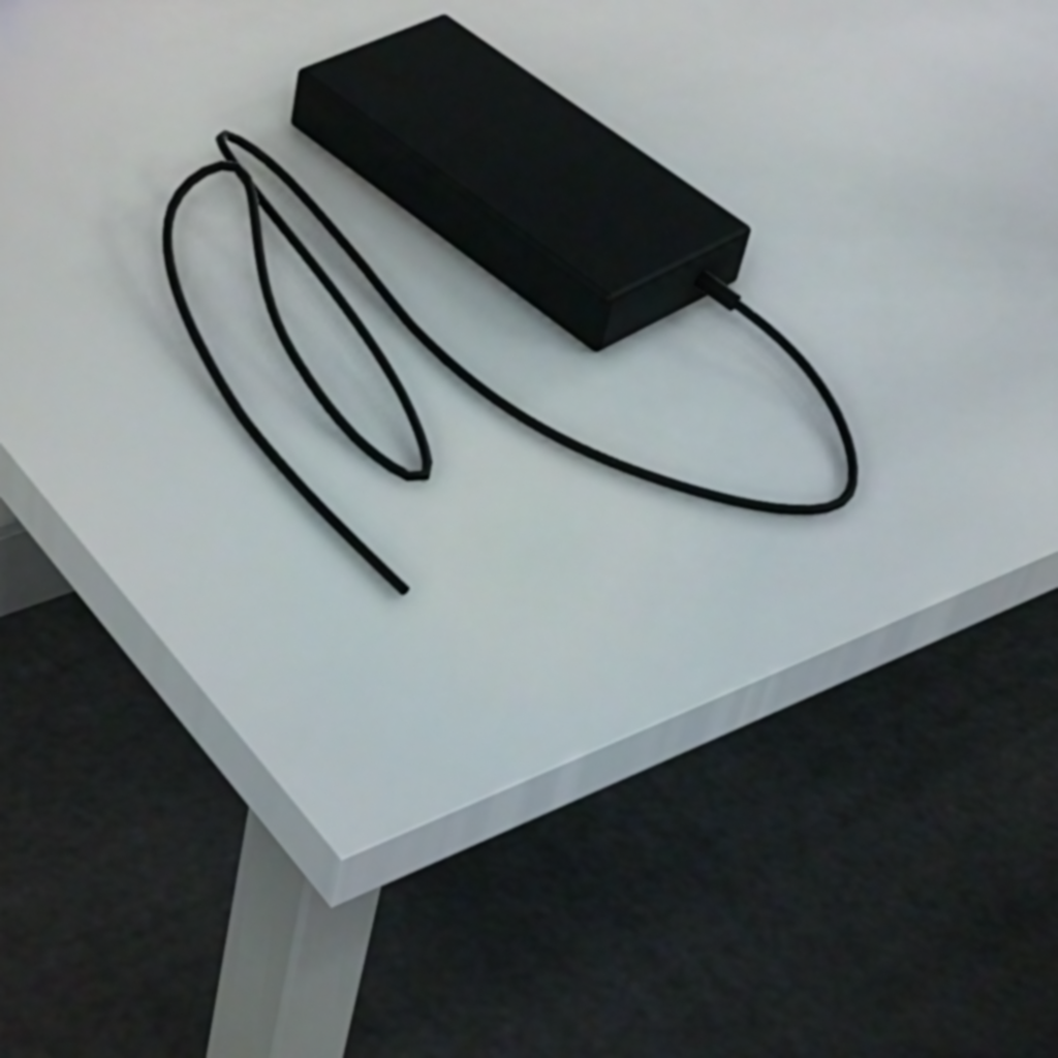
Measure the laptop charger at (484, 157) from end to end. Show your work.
Physical size ≈ 19.1 cm
Edges: (336, 54), (693, 303)
Size in the image = sqrt((693 - 336)^2 + (303 - 54)^2) = 435 px
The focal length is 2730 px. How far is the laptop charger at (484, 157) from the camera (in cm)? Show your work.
Depth = focal length * physical size / size in the image = 2730 * 19.1 / 435 = 119.9 cm
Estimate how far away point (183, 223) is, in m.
1.11
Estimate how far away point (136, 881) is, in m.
1.82
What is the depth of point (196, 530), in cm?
98.1
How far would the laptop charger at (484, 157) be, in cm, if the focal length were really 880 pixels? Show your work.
Depth = focal length * physical size / size in the image = 880 * 19.1 / 435 = 38.6 cm
